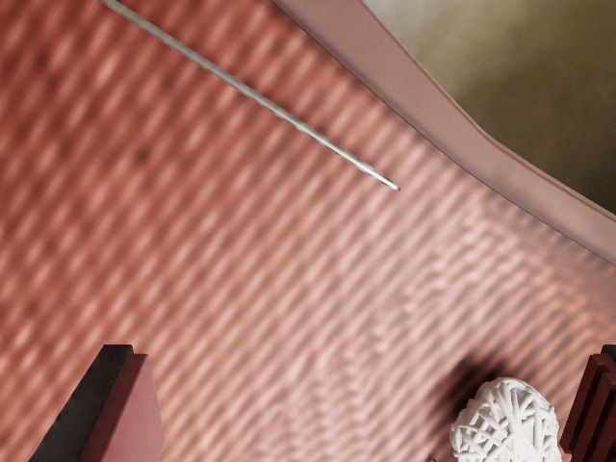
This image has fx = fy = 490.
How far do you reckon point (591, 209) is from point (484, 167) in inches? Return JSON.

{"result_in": 1.4}

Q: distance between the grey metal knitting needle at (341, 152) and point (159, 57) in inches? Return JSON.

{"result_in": 2.2}

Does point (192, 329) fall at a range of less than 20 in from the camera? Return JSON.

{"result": true}

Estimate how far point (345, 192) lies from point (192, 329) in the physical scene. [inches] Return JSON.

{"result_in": 2.5}

